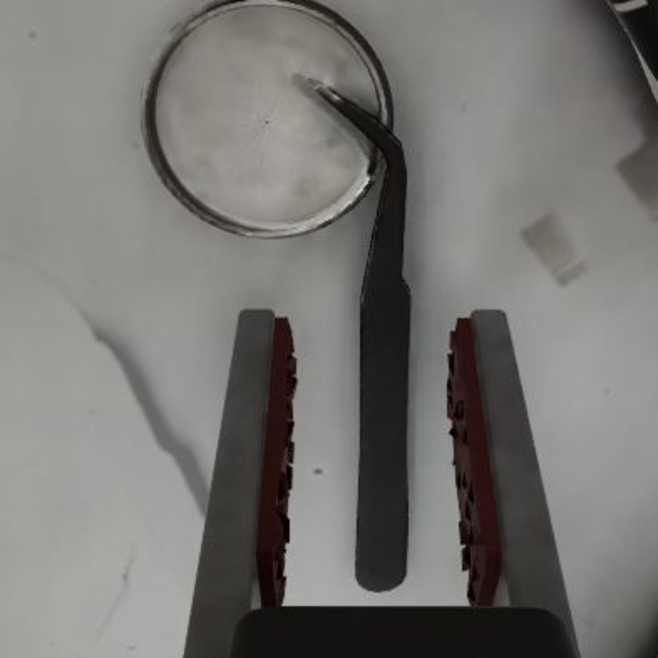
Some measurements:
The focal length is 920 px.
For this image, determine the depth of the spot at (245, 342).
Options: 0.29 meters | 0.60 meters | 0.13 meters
0.13 meters
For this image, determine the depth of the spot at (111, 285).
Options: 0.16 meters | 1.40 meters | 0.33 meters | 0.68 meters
0.16 meters
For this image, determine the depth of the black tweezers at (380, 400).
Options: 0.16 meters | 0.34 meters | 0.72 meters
0.16 meters
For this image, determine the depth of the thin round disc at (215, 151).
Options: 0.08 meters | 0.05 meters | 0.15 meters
0.15 meters
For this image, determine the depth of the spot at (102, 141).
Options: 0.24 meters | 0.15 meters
0.15 meters
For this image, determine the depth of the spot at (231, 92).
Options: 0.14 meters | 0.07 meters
0.14 meters
